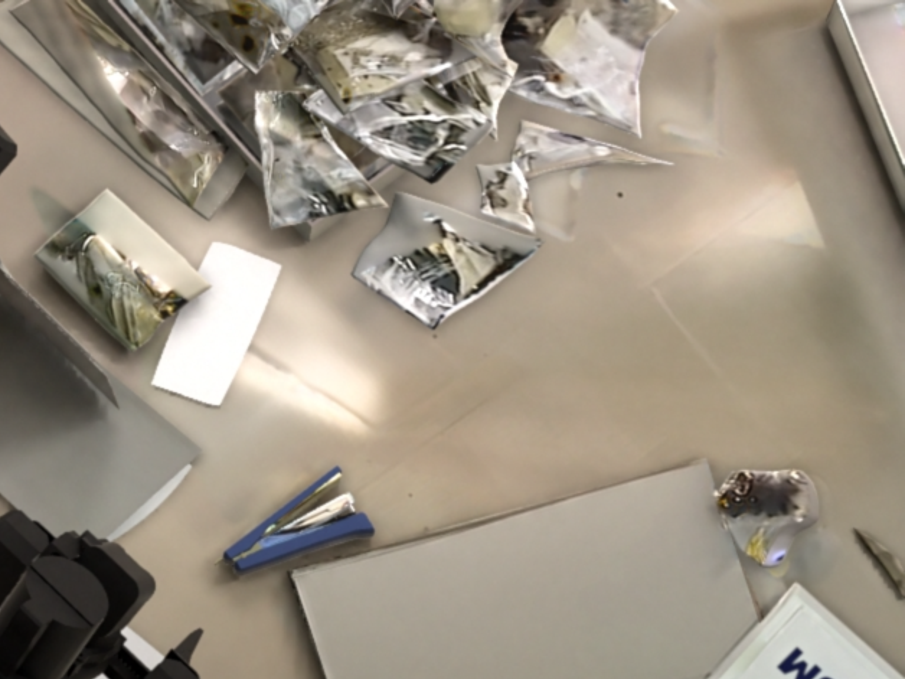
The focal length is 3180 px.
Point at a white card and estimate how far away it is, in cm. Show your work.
Location: (208, 375)
Edge pixels: (185, 396), (246, 252)
Size in pixels = sqrt((246 - 185)**2 + (396 - 252)**2) = 156 px
True size ~ 13.4 cm
Distance from the camera = focal length * true size / size in pixels = 3180 * 13.4 / 156 = 273.2 cm
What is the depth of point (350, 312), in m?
2.59
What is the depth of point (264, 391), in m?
2.56
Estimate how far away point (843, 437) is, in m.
2.59
